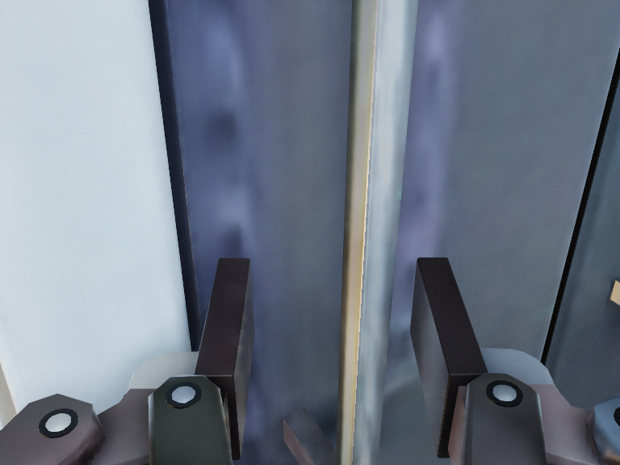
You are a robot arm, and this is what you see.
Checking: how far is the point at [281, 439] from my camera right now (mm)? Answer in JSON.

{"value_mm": 218}

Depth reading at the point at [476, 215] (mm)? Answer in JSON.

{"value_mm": 215}

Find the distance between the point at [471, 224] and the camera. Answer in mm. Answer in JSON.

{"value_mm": 215}

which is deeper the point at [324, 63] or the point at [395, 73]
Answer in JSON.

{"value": "point at [324, 63]"}

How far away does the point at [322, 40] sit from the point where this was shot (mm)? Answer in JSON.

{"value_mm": 155}

